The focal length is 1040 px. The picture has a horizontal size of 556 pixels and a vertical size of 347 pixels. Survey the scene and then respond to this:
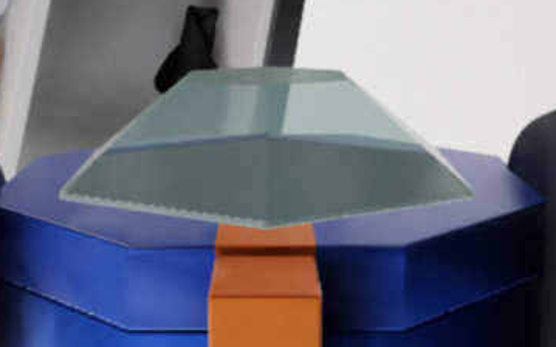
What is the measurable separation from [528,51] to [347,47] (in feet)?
0.536

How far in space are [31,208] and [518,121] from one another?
0.327m

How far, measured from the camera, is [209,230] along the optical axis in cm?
9.8

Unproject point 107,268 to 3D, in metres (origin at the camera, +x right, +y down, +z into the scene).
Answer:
(-0.016, 0.009, 0.096)

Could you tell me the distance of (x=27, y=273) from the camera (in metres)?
0.106

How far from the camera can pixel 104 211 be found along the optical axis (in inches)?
4.15

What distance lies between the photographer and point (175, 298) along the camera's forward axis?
94 millimetres

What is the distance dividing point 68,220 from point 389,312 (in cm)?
3.2

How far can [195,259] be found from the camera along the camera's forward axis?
93 mm

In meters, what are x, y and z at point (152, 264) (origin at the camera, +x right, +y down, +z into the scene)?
(-0.011, 0.008, 0.093)

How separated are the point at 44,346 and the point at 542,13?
0.338 m

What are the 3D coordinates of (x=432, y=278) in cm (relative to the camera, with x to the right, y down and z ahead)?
(1.4, 1.0, 9.7)

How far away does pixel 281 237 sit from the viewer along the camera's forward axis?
0.096 m

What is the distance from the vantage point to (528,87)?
0.408 meters

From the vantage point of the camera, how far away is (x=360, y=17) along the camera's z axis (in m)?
0.555

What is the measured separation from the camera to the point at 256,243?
0.094m
